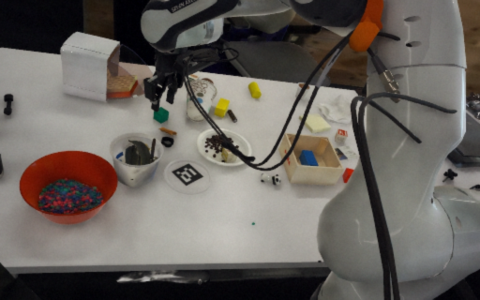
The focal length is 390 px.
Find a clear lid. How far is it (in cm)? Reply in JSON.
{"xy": [180, 173], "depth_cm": 93.1}
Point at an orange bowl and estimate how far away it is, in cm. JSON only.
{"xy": [51, 167], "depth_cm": 79.9}
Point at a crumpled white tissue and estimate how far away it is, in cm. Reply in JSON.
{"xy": [339, 103], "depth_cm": 134.1}
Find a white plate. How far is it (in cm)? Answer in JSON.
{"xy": [210, 157], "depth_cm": 97.8}
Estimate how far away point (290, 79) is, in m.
2.025
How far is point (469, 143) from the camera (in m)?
1.325
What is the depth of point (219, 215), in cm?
86.5
